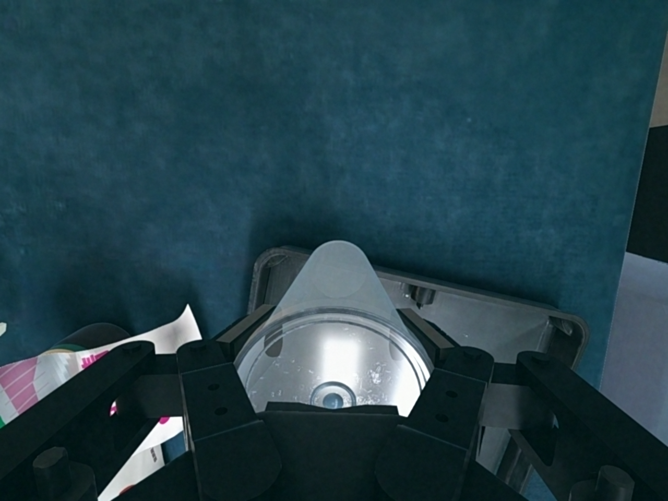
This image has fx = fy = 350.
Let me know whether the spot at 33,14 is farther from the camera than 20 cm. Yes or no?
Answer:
Yes.
